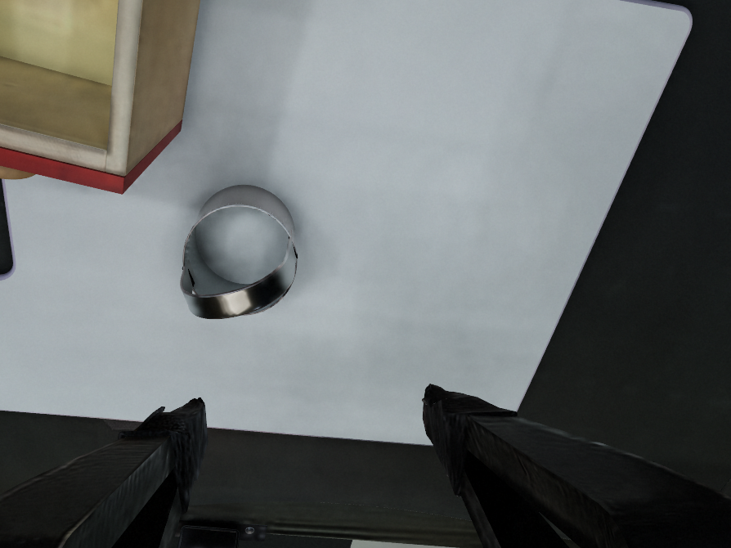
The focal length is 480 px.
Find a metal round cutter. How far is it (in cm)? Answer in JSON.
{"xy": [241, 298], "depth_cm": 19.4}
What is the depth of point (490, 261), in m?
0.274
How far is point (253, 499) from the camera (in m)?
0.364
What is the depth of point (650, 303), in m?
0.299
